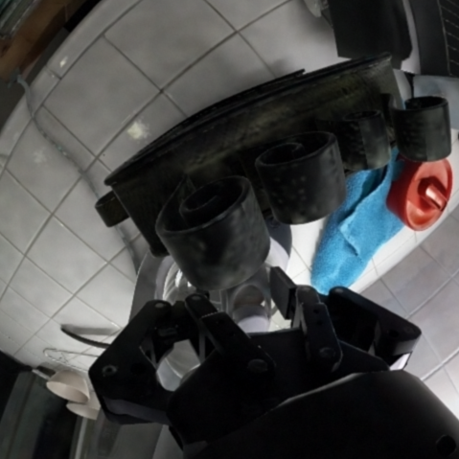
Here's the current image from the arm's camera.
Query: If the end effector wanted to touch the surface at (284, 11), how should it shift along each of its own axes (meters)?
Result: 0.074 m to the right, then 0.275 m up, then 0.085 m forward
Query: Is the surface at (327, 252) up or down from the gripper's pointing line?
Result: down
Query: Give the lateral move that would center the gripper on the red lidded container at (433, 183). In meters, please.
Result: 0.306 m to the right
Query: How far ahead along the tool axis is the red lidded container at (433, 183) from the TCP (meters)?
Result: approximately 0.071 m
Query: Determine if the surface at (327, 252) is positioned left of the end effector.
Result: no
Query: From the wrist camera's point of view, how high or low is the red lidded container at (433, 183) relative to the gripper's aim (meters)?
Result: 0.088 m up
